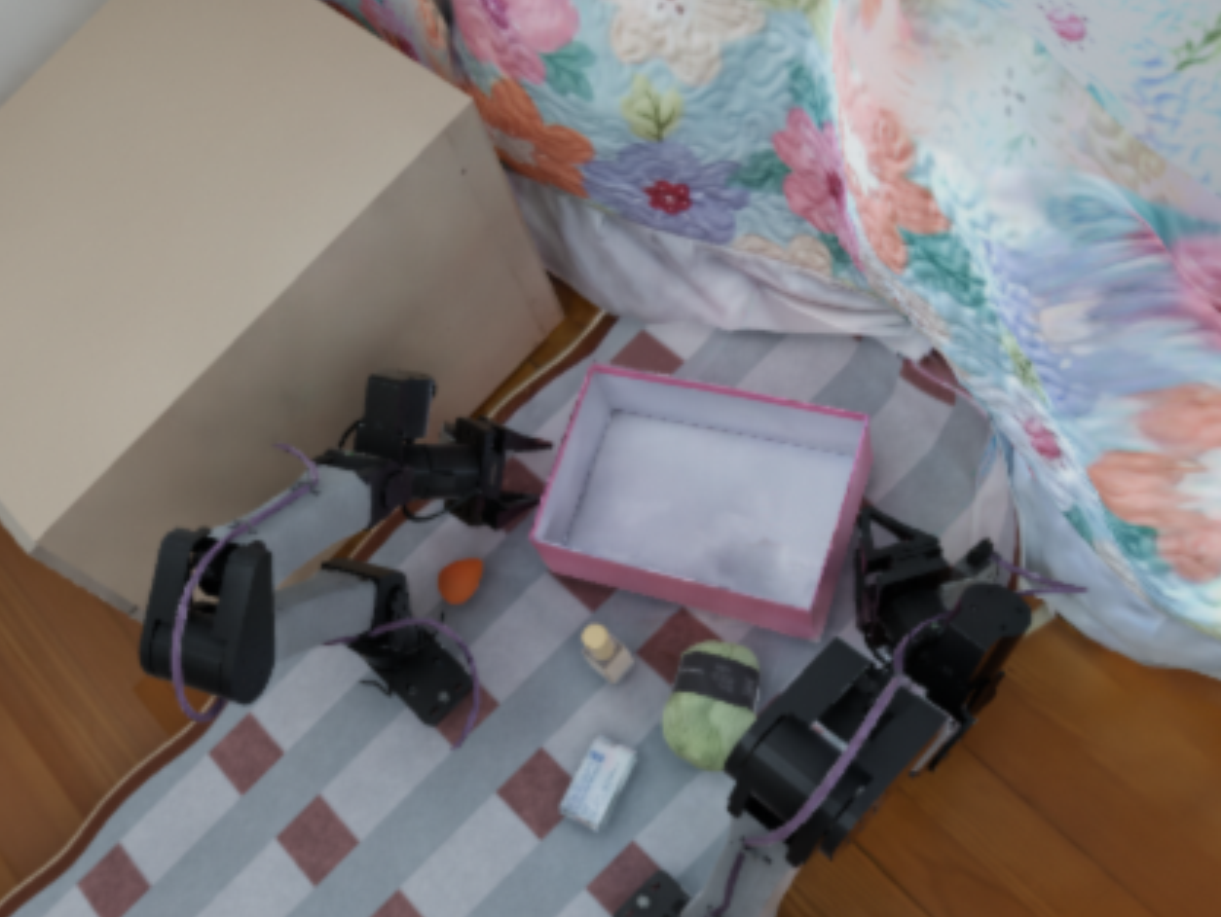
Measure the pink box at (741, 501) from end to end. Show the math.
Real size ≈ 30.3 cm
Opposite edges: (558, 452), (852, 531)
Apparent size = √((852 − 558)² + (531 − 452)²) = 304 px
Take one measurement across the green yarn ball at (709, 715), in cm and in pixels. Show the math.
Real size ≈ 12.3 cm
Opposite edges: (694, 764), (732, 642)
Apparent size = √((732 − 694)² + (764 − 642)²) = 128 px
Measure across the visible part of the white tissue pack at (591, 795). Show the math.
Real size ≈ 8.7 cm
Opposite edges: (578, 823), (617, 744)
Apparent size = √((617 − 578)² + (823 − 744)²) = 88 px
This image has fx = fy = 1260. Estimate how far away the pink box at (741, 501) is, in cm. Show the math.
Distance = focal length × real size / apparent size = 1260 × 30.3 / 304 = 125.6 cm
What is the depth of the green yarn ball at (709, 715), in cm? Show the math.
Distance = focal length × real size / apparent size = 1260 × 12.3 / 128 = 121.1 cm
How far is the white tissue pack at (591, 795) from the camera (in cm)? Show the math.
Distance = focal length × real size / apparent size = 1260 × 8.7 / 88 = 124.6 cm
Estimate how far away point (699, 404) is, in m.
1.309
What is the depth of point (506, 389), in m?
1.469
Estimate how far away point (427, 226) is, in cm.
120.5
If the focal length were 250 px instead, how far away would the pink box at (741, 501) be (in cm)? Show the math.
Distance = focal length × real size / apparent size = 250 × 30.3 / 304 = 24.9 cm
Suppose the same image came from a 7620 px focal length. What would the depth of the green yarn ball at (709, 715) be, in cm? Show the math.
Distance = focal length × real size / apparent size = 7620 × 12.3 / 128 = 732.2 cm
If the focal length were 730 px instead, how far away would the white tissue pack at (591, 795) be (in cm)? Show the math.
Distance = focal length × real size / apparent size = 730 × 8.7 / 88 = 72.2 cm
